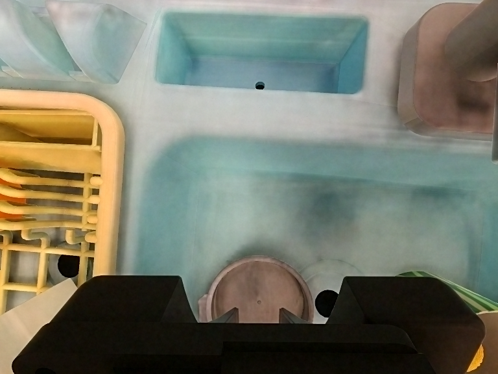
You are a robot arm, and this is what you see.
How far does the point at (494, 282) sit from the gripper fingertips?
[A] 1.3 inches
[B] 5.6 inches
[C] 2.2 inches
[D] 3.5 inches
B

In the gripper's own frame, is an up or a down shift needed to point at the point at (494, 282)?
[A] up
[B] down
A

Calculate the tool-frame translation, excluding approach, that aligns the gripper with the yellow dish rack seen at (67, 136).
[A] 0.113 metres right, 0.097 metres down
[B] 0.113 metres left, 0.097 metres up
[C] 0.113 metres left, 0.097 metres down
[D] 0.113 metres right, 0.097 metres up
B

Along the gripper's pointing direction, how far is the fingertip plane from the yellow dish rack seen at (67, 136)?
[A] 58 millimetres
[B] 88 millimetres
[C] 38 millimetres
C

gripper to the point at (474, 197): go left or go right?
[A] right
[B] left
A

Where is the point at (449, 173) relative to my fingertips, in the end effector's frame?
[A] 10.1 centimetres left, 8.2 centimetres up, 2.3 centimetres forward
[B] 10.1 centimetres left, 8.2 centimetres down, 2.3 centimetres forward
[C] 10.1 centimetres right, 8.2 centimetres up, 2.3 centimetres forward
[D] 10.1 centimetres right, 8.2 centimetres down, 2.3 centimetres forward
C

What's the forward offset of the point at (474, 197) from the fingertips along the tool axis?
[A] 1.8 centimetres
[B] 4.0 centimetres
B

